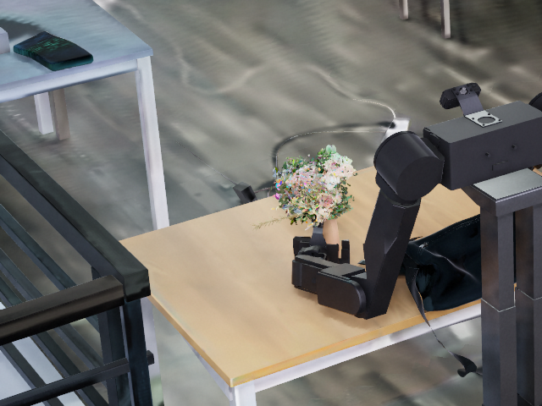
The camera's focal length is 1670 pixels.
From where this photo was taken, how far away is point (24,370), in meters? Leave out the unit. 4.88
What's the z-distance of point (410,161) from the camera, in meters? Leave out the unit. 3.63
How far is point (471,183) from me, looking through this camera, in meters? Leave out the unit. 3.72
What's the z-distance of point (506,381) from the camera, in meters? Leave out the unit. 3.87
